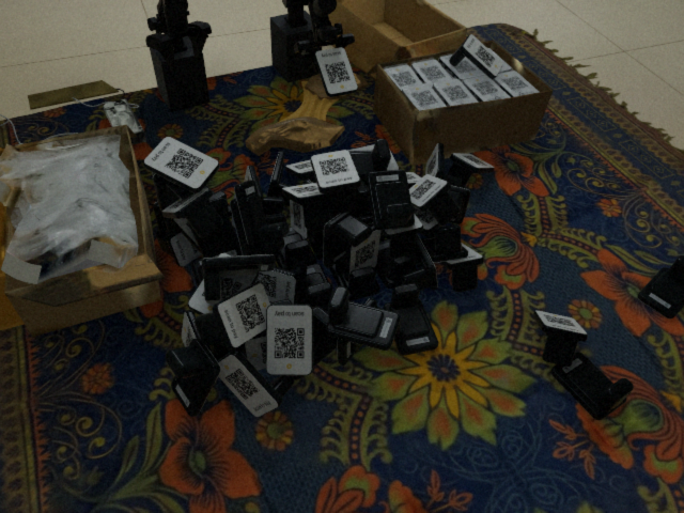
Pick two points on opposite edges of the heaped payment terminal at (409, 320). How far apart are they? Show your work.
Real size ~ 16.8 cm
Edges: (397, 286), (420, 352)
Size in the image = sqrt((420 - 397)**2 + (352 - 286)**2) = 70 px
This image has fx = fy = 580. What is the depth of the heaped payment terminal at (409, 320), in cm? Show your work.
Depth = focal length * real size / size in the image = 580 * 16.8 / 70 = 139.2 cm
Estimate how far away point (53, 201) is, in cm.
138.8
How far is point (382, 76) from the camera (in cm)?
190.3
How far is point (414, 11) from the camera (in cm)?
230.8
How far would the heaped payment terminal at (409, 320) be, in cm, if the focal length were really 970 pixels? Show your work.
Depth = focal length * real size / size in the image = 970 * 16.8 / 70 = 232.8 cm
